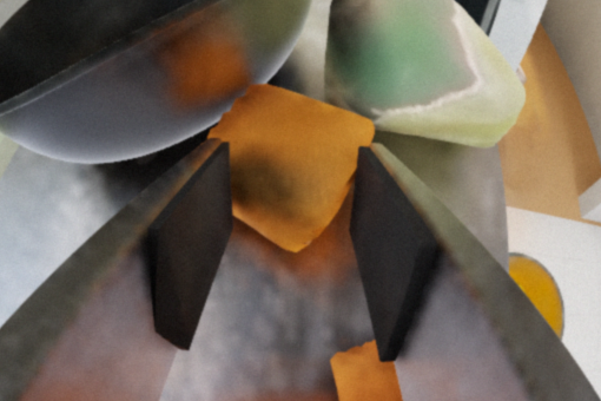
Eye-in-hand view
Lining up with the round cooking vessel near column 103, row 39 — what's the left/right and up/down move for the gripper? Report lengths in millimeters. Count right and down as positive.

-145, -67

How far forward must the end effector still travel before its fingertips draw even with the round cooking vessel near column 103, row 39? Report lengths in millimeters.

127

